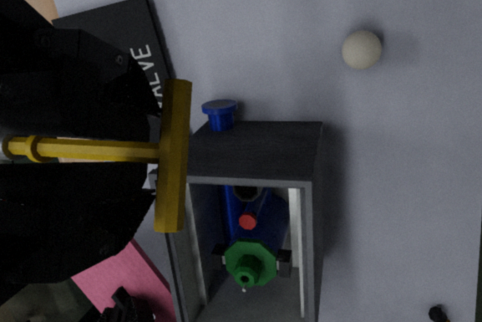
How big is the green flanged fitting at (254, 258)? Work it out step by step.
Physical size ≈ 4.8 cm
Opposite edges: (233, 275), (269, 247)
Apparent size = sqrt((269 - 233)^2 + (275 - 247)^2) = 46 px
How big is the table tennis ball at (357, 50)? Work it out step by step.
Physical size ≈ 3.9 cm
Opposite edges: (341, 50), (381, 50)
Apparent size = 381 - 341 = 40 px
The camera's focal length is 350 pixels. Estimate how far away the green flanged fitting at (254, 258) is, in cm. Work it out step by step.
Distance = focal length * physical size / apparent size = 350 * 4.8 / 46 = 36.5 cm
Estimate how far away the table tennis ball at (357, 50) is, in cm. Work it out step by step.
Distance = focal length * physical size / apparent size = 350 * 3.9 / 40 = 34.1 cm
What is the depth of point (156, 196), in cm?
17.7
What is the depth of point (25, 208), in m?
0.101
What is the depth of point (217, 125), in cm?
41.3
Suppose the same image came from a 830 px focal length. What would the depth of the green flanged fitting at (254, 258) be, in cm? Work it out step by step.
Distance = focal length * physical size / apparent size = 830 * 4.8 / 46 = 86.6 cm
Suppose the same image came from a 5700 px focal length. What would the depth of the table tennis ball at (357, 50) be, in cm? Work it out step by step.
Distance = focal length * physical size / apparent size = 5700 * 3.9 / 40 = 555.8 cm
